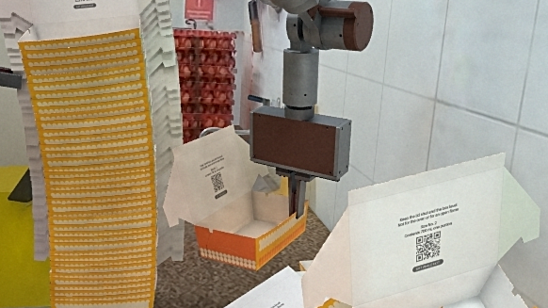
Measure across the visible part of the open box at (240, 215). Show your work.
Physical size ≈ 22.8 cm
Endpoints: (174, 148), (278, 253)
Apparent size = √((278 − 174)² + (253 − 148)²) = 148 px
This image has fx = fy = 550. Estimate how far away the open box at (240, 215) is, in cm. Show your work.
Depth = focal length × physical size ÷ apparent size = 550 × 22.8 ÷ 148 = 84.7 cm
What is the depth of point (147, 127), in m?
0.832
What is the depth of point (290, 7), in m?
0.663
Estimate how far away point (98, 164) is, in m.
0.838
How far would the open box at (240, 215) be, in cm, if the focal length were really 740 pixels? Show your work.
Depth = focal length × physical size ÷ apparent size = 740 × 22.8 ÷ 148 = 114.0 cm
